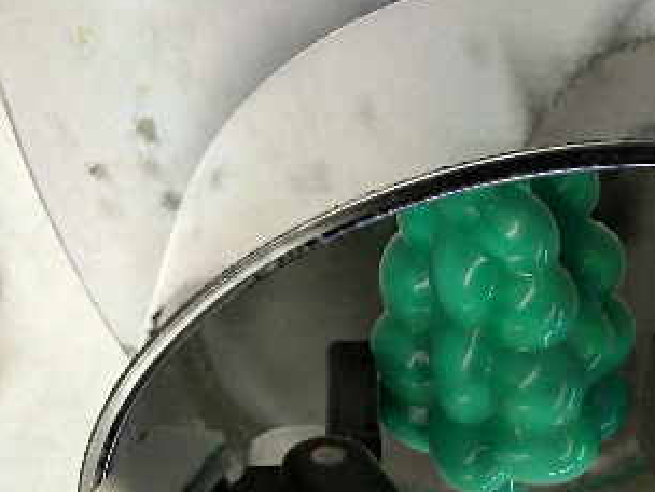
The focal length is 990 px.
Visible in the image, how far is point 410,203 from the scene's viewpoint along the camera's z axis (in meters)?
0.098

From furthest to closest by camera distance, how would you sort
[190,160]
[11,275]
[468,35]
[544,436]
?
[11,275]
[190,160]
[544,436]
[468,35]

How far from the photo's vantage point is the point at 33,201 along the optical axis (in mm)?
861

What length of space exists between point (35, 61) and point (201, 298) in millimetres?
70

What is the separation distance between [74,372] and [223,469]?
90.4cm

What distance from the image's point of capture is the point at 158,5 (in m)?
0.151

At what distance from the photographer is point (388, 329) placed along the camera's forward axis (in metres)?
0.157

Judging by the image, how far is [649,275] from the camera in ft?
0.596

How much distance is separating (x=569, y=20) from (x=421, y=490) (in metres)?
0.119

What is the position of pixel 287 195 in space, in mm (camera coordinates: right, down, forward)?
(-5, -6, 113)

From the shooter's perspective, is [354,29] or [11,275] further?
[11,275]

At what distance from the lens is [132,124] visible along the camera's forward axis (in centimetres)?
16.4

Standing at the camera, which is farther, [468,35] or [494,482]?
[494,482]

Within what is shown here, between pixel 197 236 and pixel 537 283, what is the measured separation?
48mm

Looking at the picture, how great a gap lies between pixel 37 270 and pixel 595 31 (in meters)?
0.842

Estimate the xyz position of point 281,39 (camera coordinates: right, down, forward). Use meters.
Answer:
(-0.007, -0.032, 0.155)

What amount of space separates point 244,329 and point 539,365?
65 mm

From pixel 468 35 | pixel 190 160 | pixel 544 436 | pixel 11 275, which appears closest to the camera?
pixel 468 35

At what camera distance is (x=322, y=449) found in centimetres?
12.5

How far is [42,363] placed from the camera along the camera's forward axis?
3.210 ft

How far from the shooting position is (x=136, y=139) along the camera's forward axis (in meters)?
0.166

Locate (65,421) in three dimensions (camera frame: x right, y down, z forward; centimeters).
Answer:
(-27.3, 18.3, 102.9)
